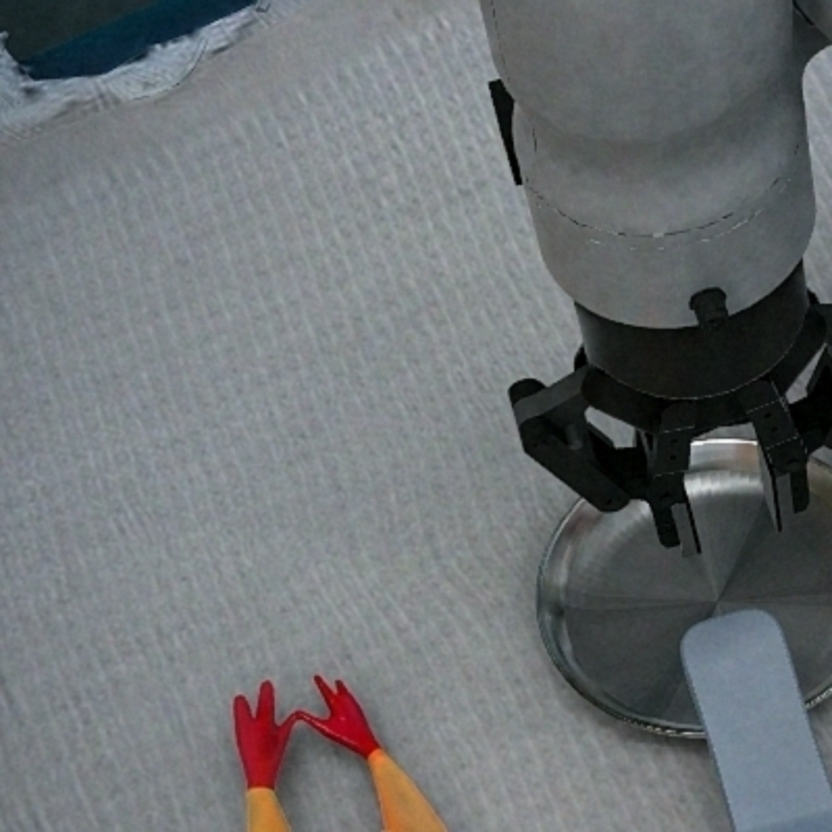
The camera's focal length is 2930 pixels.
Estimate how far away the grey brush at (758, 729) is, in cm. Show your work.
Real span ≈ 3.8 cm
Endpoints: (707, 745), (808, 715)
Span in the image = √((808 − 707)² + (745 − 715)²) = 105 px
Distance = focal length × real span ÷ span in the image = 2930 × 3.8 ÷ 105 = 106.0 cm
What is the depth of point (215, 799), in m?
1.099
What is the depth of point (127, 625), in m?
1.154
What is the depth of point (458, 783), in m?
1.091
